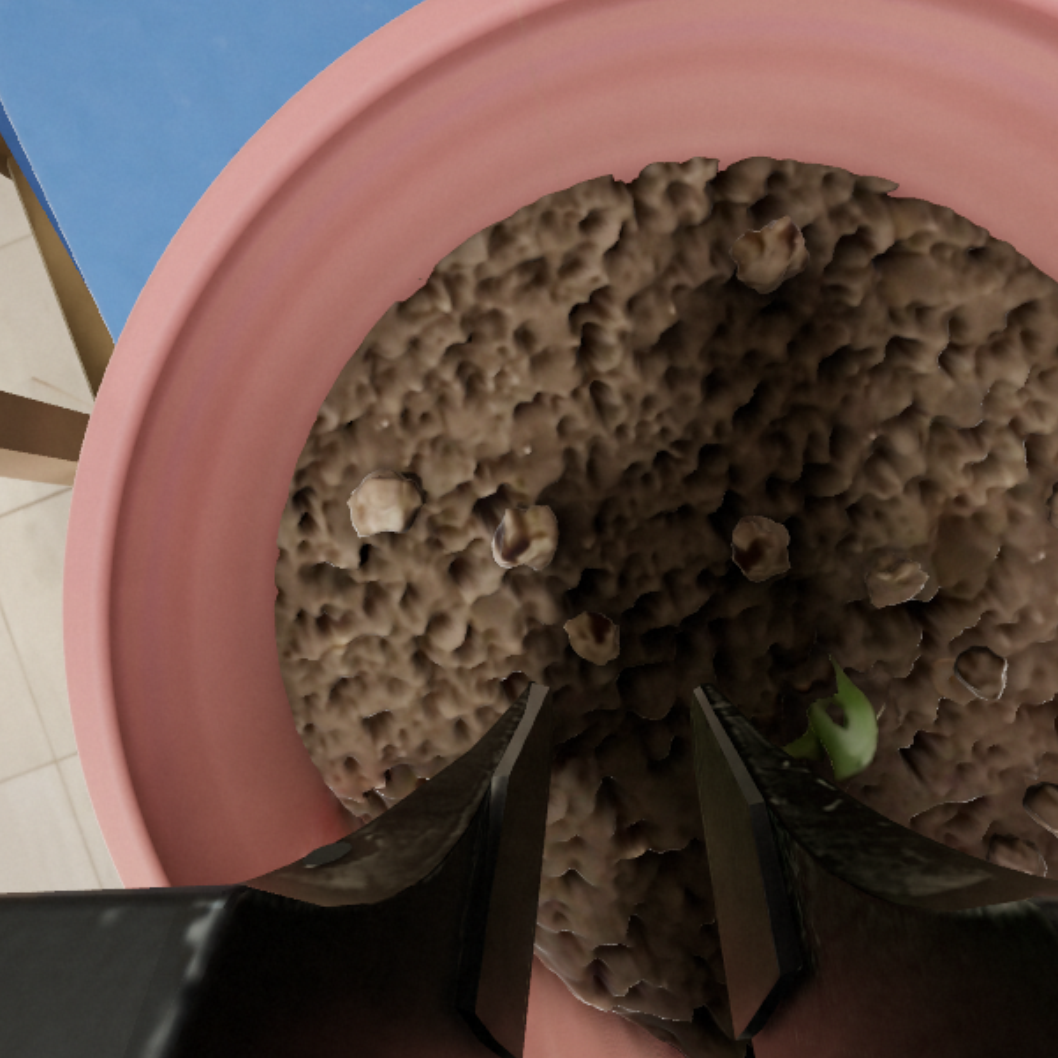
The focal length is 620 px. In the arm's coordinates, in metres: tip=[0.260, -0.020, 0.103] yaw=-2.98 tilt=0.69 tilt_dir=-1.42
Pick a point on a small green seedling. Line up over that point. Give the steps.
Small green seedling: at (863, 738)
Spot straight below the gripper: (615, 638)
Gap right in the picture ≈ 0.072 m
Gap up in the picture ≈ -0.031 m
Picture right, in the arm's axes = (cos(yaw), sin(yaw)) = (cos(-2.98), sin(-2.98)) = (-0.987, -0.161)
Picture up, in the arm's axes = (-sin(yaw), cos(yaw)) = (0.161, -0.987)
Move = gap right × picture right + gap up × picture up = 0.072 × (-0.987, -0.161) + (-0.031) × (0.161, -0.987) = (-0.076, 0.019) m
Goal = tip + move = (0.260, -0.020) + (-0.076, 0.019) = (0.184, -0.001) m
Distance to move = √((-0.076)² + 0.019²) = 0.078 m
Lined up already (within 0.02 m)? 0.078 ≥ 0.02, so no
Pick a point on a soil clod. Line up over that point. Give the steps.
Soil clod: at (537, 527)
Spot straight below the gripper: (615, 638)
Gap right in the picture ≈ -0.021 m
Gap up in the picture ≈ 0.033 m
Picture right, in the arm's axes = (cos(yaw), sin(yaw)) = (cos(-2.98), sin(-2.98)) = (-0.987, -0.161)
Picture up, in the arm's axes = (-sin(yaw), cos(yaw)) = (0.161, -0.987)
Move = gap right × picture right + gap up × picture up = -0.021 × (-0.987, -0.161) + 0.033 × (0.161, -0.987) = (0.026, -0.029) m
Goal = tip + move = (0.260, -0.020) + (0.026, -0.029) = (0.286, -0.049) m
Distance to move = √(0.026² + (-0.029)²) = 0.039 m
Lined up already (within 0.02 m)? 0.039 ≥ 0.02, so no
